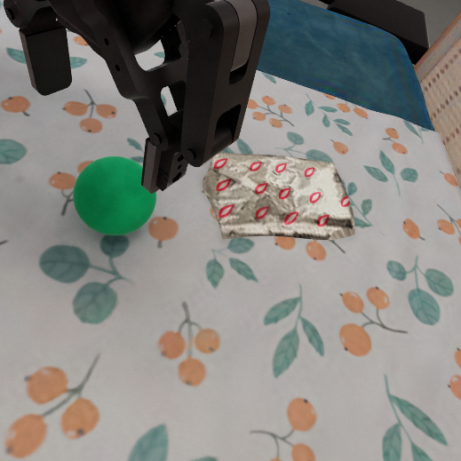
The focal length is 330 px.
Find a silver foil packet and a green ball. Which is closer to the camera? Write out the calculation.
Silver foil packet: pixel (312, 190), depth: about 35.6 cm
Green ball: pixel (101, 209), depth: about 23.2 cm
Comparison: 23.2 < 35.6
Closer: green ball
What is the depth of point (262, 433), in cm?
22.3
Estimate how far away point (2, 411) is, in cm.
19.5
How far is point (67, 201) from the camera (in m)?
0.282
